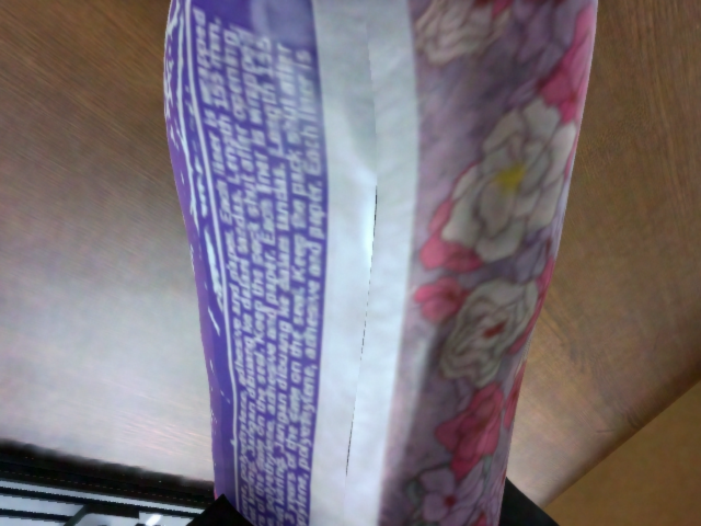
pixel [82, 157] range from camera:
22.9 cm
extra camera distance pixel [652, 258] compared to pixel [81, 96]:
30.5 cm
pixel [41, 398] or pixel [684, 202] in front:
Pixel [41, 398]
